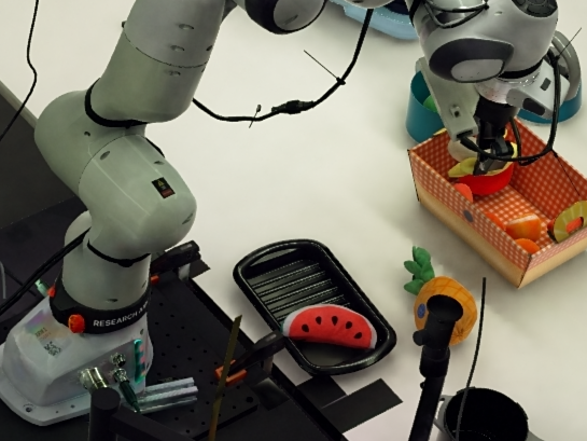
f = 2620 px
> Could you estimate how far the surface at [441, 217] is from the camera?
In camera coordinates, the surface at [441, 217] has a depth of 3.82 m.
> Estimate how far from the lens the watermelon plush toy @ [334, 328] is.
The watermelon plush toy @ [334, 328] appears at a camera distance of 3.60 m.
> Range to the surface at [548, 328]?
From the look of it, the surface at [548, 328] is 3.70 m from the camera.
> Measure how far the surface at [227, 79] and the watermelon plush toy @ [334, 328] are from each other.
Measured in 3D, the distance from the surface at [227, 79] to the watermelon plush toy @ [334, 328] is 0.56 m.
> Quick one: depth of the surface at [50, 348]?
The z-distance from the camera to the surface at [50, 348] is 3.36 m.
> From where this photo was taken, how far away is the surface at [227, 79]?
The depth of the surface at [227, 79] is 4.00 m.
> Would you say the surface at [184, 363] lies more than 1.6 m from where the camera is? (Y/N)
Y
